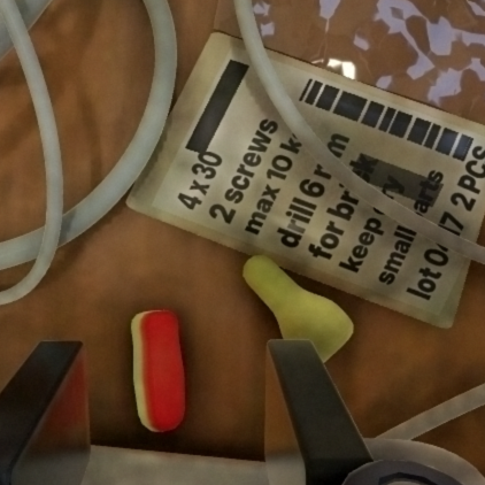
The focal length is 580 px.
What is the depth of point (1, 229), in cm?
14.0
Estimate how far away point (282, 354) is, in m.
0.085
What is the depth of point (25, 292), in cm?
11.4
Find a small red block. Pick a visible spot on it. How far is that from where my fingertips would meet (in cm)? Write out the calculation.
Where the fingertips would meet: at (176, 399), depth ≈ 9.5 cm
Small red block: at (166, 378), depth ≈ 12.5 cm
Forward = object depth − fingertip depth = 12.5 − 9.5 = 3.0 cm
Right of the fingertips ≈ -0.4 cm
Down from the fingertips ≈ 0.4 cm
Straight-line distance = √(forward² + right² + down²) = √(3.0² + (-0.4)² + 0.4²) = 3.1 cm
